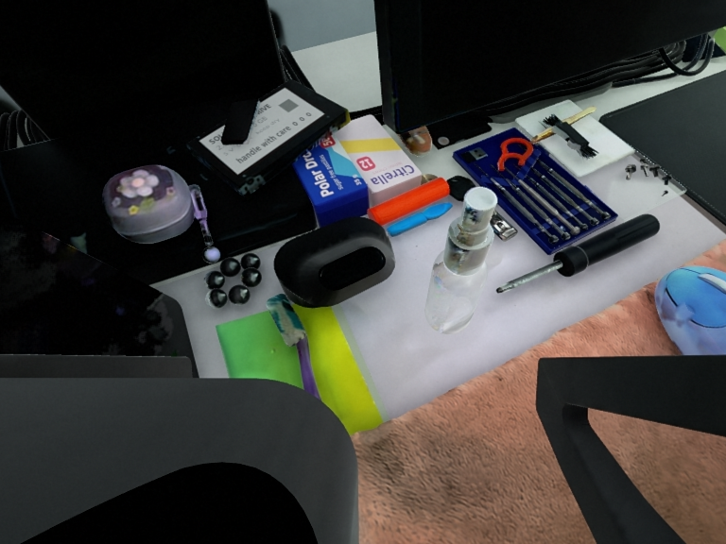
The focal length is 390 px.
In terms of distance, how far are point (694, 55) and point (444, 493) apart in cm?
51.0

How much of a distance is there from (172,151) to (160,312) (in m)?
0.14

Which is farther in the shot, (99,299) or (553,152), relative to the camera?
(553,152)

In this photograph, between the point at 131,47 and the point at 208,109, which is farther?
the point at 208,109

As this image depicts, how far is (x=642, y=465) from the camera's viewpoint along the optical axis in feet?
0.63

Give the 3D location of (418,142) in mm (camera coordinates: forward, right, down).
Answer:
(319, 47, -108)

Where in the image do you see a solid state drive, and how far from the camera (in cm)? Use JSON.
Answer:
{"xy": [293, 112], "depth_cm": 30.2}

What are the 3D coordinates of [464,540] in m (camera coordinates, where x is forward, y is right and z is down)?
(0.176, 0.048, 0.124)

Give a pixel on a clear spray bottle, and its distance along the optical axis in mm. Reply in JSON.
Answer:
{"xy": [450, 295], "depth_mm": 202}

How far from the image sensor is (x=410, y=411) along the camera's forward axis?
21.3 centimetres

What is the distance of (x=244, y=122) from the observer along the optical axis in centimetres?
29.6

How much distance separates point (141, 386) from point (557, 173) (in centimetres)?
34.9

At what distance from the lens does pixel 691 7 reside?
0.926 ft

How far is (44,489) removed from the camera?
0.01 meters

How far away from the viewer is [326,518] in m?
0.02

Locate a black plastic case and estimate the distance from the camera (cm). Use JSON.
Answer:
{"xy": [307, 263], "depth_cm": 23.8}

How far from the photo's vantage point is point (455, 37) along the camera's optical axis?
0.22m

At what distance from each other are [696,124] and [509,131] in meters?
0.17

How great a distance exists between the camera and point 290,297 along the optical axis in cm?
25.3

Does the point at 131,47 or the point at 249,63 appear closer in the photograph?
the point at 131,47
